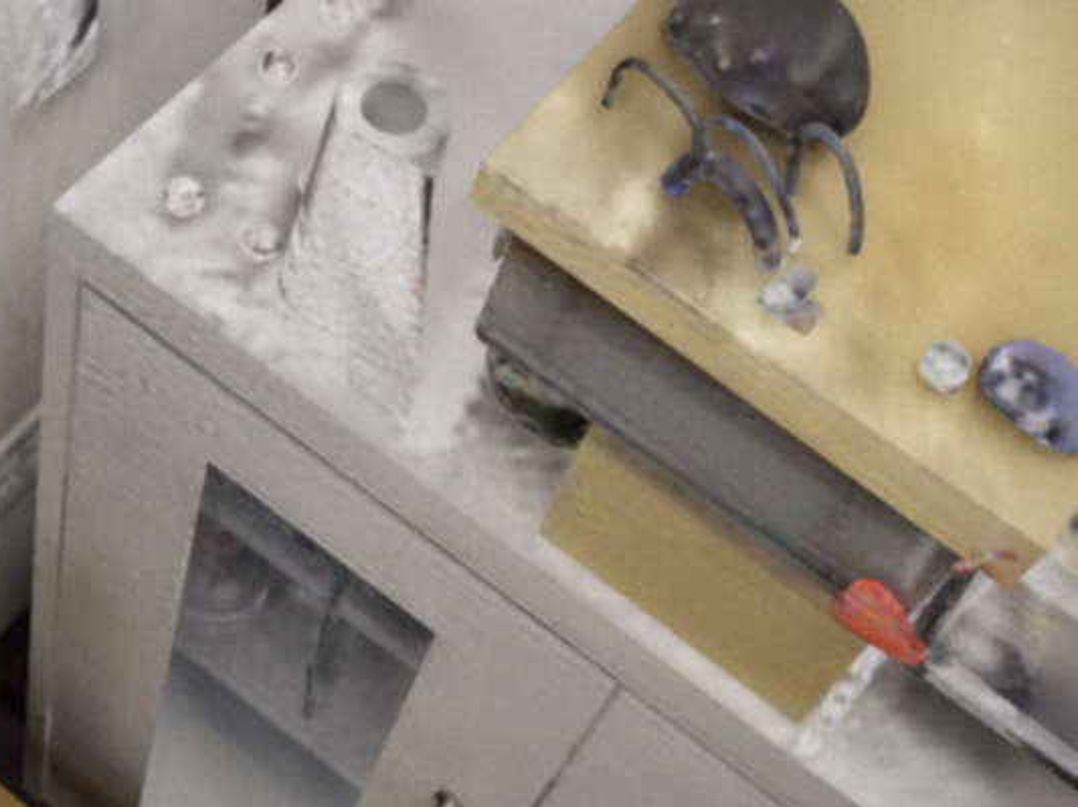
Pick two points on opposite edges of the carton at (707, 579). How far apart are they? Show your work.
True size: about 18.7 cm
Opposite edges: (566, 475), (839, 678)
Size in the image = sqrt((839 - 566)^2 + (678 - 475)^2) = 340 px
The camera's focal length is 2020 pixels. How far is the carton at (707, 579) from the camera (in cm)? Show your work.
Depth = focal length * true size / size in the image = 2020 * 18.7 / 340 = 111.1 cm
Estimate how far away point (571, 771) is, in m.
1.346
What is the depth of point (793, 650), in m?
1.119
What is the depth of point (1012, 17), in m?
1.103
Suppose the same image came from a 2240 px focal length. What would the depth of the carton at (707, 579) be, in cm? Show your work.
Depth = focal length * true size / size in the image = 2240 * 18.7 / 340 = 123.2 cm
